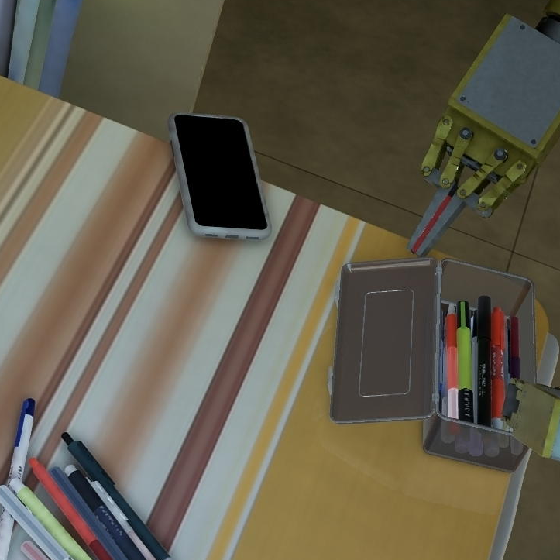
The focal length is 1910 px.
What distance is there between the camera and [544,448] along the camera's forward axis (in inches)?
49.84

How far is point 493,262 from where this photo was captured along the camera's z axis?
9.395ft

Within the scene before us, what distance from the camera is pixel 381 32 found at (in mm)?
3215

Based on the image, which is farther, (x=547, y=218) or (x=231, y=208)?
(x=547, y=218)

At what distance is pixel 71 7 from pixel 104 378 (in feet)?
3.45

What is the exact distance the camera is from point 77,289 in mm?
1533

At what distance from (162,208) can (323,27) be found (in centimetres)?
160.6

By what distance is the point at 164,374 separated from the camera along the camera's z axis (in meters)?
1.49

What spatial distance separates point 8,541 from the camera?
1330mm

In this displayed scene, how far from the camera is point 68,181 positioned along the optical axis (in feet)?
5.32

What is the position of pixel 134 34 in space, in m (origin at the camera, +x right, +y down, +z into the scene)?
(-0.187, -0.315, 2.441)

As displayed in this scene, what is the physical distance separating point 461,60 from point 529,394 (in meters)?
1.94

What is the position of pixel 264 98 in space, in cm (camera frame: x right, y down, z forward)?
(-2.4, -28.6, 300.6)

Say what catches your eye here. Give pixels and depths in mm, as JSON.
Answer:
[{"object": "black phone", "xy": [217, 140], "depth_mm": 1694}, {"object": "slim red pen", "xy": [57, 492], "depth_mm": 1369}, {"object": "wine red pen", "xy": [513, 331], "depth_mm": 1595}, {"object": "black marker", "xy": [484, 389], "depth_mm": 1523}, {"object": "dark teal pen", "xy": [94, 475], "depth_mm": 1391}, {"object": "navy pen", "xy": [97, 506], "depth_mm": 1364}]

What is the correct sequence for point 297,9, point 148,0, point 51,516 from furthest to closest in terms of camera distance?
1. point 297,9
2. point 148,0
3. point 51,516

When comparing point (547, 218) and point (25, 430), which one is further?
point (547, 218)

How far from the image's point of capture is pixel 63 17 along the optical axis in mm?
2438

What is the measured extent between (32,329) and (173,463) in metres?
0.16
